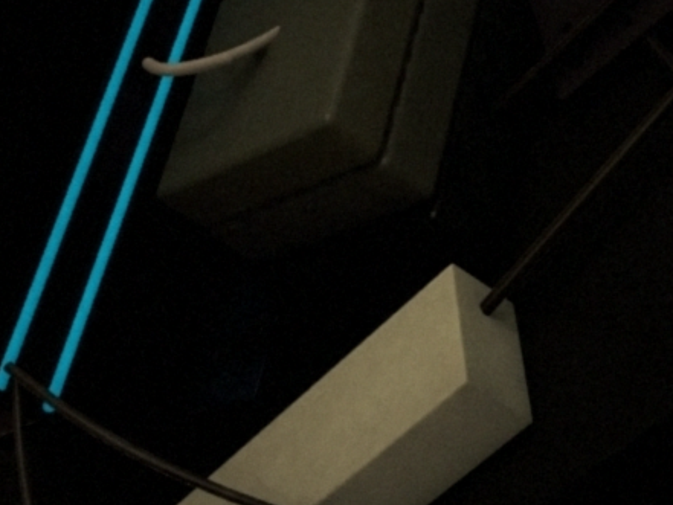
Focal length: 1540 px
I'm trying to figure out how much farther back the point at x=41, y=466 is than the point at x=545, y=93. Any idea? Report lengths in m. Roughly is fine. 0.19
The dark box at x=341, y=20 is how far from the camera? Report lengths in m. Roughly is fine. 0.59
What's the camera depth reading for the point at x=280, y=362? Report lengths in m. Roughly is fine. 0.69
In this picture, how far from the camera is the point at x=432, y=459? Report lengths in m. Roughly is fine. 0.55
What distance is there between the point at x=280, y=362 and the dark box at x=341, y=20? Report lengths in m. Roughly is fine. 0.18
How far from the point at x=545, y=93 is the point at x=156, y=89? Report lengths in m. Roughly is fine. 0.16
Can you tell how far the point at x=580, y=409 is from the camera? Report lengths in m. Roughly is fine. 0.53
